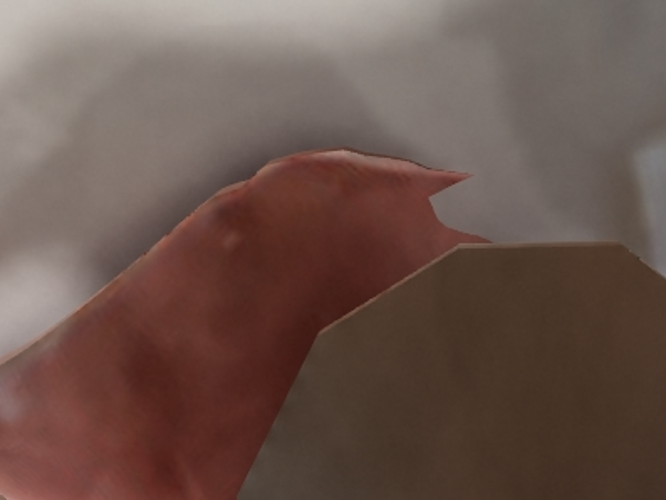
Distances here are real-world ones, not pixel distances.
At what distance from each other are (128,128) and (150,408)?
40 millimetres

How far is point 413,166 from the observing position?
0.210m

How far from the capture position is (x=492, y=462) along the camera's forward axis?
0.513ft

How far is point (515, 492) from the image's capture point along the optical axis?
0.510ft

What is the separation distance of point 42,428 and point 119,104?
4.6cm

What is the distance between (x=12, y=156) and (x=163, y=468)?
5.0 centimetres

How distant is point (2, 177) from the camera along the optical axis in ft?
0.719

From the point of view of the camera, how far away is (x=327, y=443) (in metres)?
0.162

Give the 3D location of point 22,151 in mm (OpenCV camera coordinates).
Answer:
(-43, -14, 217)

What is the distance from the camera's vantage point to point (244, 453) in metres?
0.202

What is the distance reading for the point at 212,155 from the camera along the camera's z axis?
0.703ft

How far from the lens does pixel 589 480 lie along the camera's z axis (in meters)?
0.155

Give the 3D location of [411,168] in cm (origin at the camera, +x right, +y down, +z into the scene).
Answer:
(1.1, -1.1, 21.0)

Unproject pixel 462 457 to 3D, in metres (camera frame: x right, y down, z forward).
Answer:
(0.013, 0.021, 0.157)

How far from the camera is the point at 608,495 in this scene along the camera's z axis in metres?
0.155
